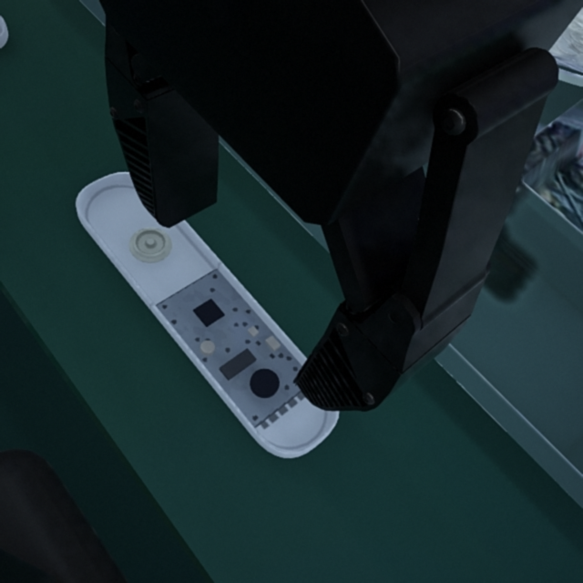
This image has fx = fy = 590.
For a two-finger grasp, how wide is the small white button located at [160, 241]? Use cm.

1.8 cm

